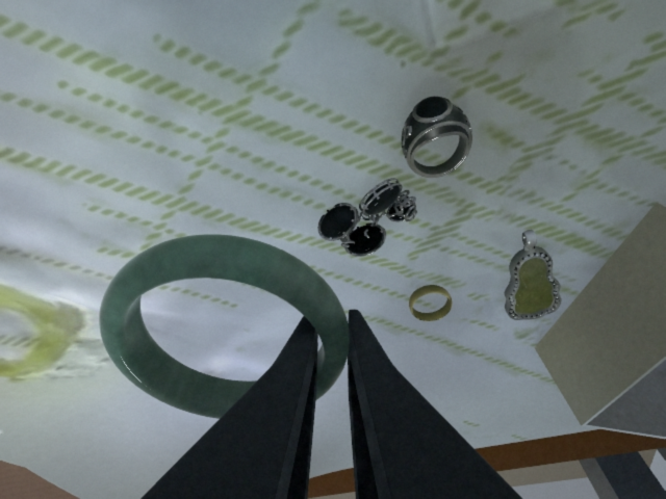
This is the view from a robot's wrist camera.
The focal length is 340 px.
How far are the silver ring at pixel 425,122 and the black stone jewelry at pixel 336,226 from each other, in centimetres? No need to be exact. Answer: 5 centimeters
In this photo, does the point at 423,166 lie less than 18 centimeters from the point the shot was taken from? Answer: yes
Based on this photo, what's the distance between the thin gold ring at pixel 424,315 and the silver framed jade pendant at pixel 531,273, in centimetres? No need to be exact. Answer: 6 centimeters
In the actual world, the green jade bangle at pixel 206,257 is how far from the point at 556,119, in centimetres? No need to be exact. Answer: 13 centimeters
